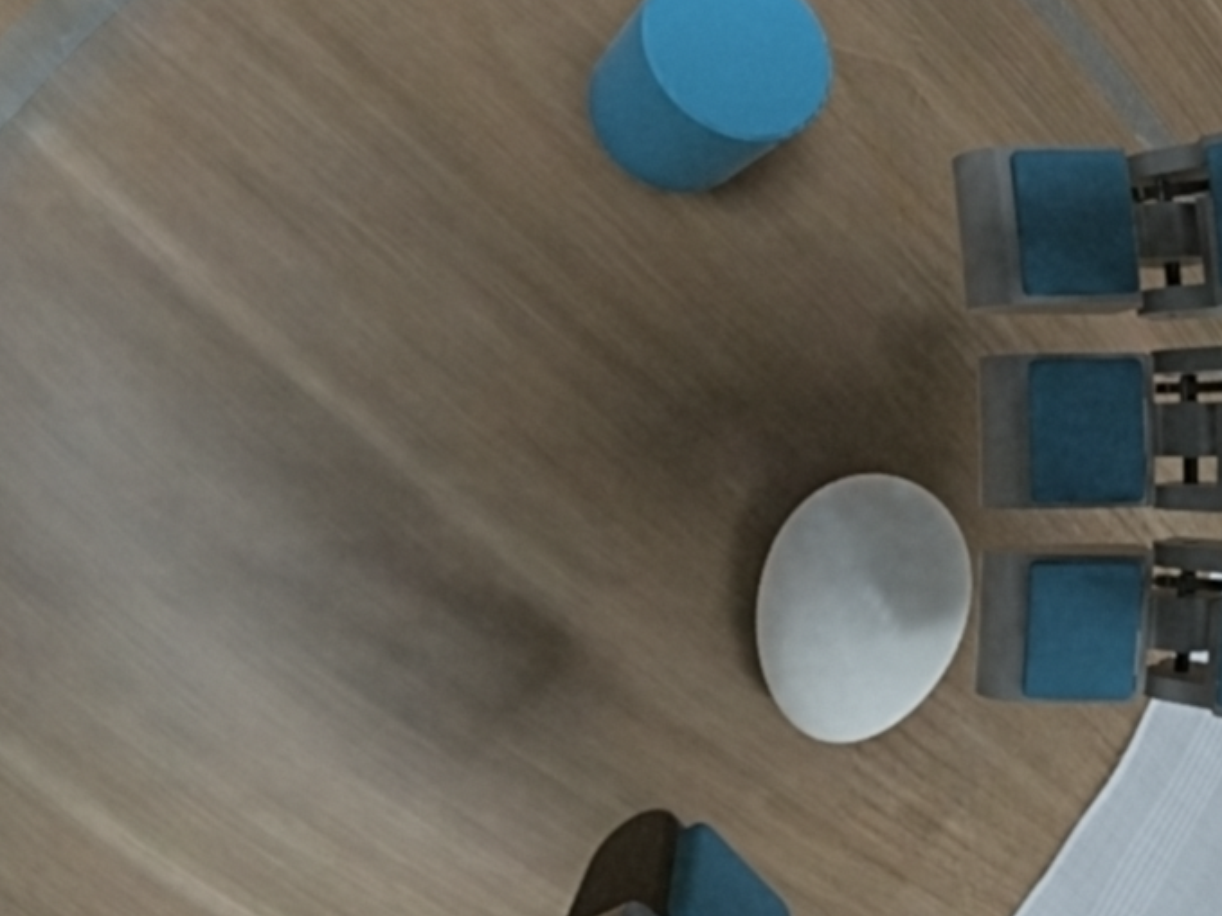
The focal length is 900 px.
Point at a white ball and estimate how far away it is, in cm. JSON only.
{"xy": [841, 594], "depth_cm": 17.5}
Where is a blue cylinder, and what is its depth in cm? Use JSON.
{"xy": [758, 45], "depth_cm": 17.0}
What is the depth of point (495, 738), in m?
0.19
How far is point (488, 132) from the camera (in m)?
0.19
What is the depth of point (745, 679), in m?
0.21
